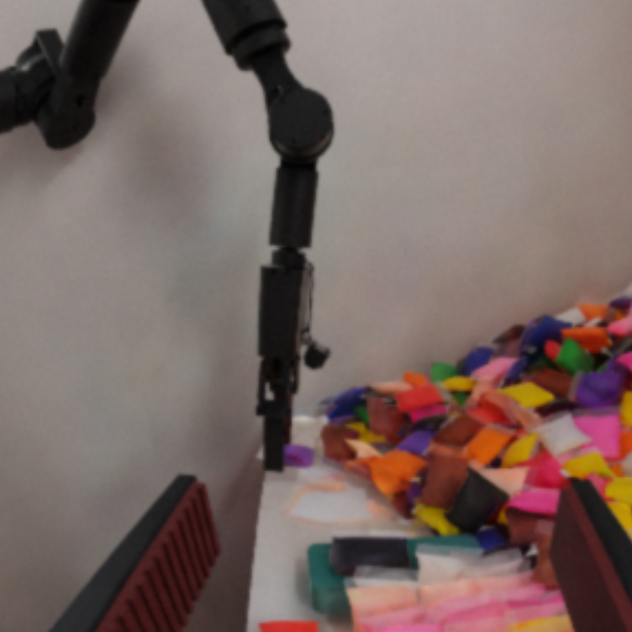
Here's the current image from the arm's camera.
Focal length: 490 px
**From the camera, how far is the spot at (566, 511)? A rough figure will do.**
About 0.09 m.

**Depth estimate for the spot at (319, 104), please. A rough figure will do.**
About 0.42 m.

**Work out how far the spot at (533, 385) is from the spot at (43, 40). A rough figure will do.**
About 0.84 m.

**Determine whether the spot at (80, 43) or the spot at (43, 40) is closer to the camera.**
The spot at (80, 43).

